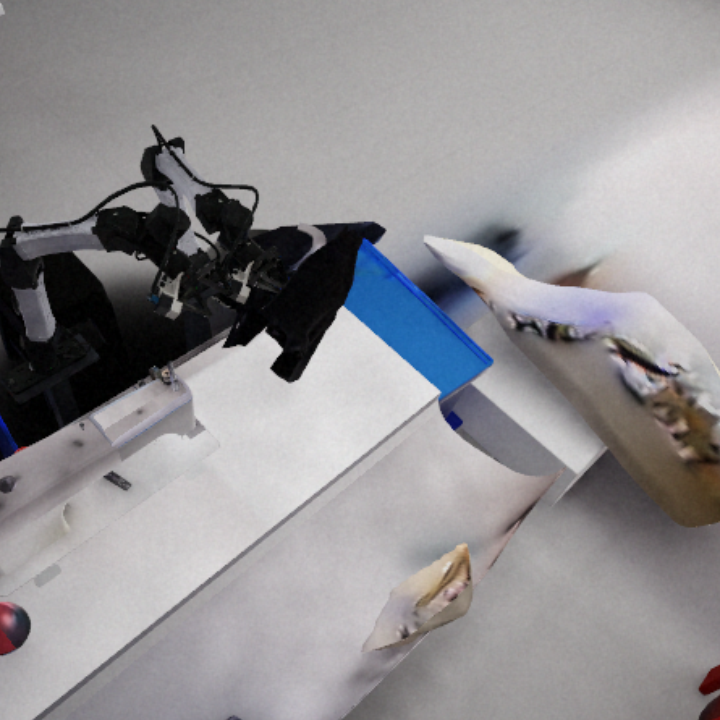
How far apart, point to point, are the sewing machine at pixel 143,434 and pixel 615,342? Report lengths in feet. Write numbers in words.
five feet
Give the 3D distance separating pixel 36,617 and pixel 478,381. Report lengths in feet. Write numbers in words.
five feet
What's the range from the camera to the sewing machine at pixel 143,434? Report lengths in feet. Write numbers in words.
five feet
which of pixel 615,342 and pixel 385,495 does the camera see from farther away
pixel 615,342
